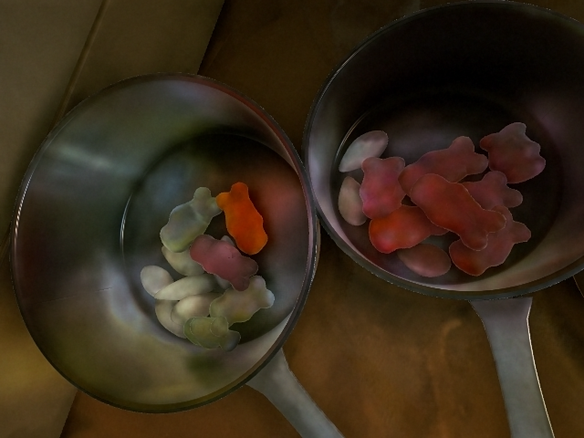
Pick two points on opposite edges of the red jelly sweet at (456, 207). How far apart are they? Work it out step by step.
Physical size ≈ 1.2 cm
Edges: (442, 227), (468, 192)
Apparent size = √((468 - 442)² + (227 - 192)²) = 44 px
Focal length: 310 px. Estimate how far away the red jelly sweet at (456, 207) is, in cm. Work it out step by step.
Distance = focal length × physical size / apparent size = 310 × 1.2 / 44 = 8.5 cm
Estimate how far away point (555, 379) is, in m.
0.084
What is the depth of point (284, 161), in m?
0.111
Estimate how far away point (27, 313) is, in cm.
8.2
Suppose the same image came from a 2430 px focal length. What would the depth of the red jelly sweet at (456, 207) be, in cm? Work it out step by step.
Distance = focal length × physical size / apparent size = 2430 × 1.2 / 44 = 66.3 cm
